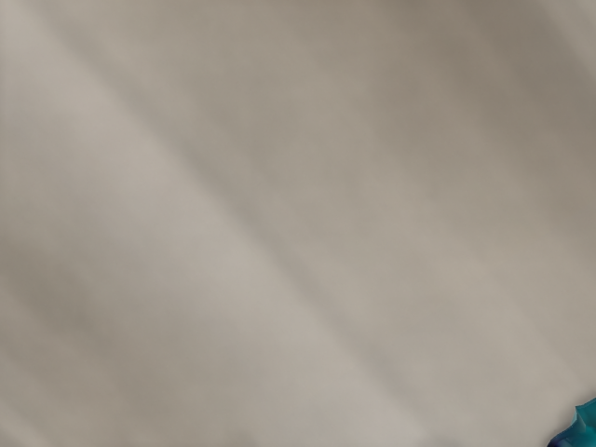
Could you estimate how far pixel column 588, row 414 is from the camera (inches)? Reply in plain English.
Measured from the camera, pixel column 588, row 414 is 6.7 inches away.
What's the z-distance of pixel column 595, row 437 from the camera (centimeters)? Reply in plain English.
Pixel column 595, row 437 is at a depth of 16.9 centimeters.
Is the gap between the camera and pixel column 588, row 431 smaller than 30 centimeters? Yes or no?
Yes
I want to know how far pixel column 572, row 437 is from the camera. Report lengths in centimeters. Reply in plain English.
Seen from the camera, pixel column 572, row 437 lies at a depth of 17.2 centimeters.
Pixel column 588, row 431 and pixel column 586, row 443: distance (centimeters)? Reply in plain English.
Measured point to point, pixel column 588, row 431 and pixel column 586, row 443 are 0.5 centimeters apart.
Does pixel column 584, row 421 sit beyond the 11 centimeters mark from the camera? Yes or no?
Yes
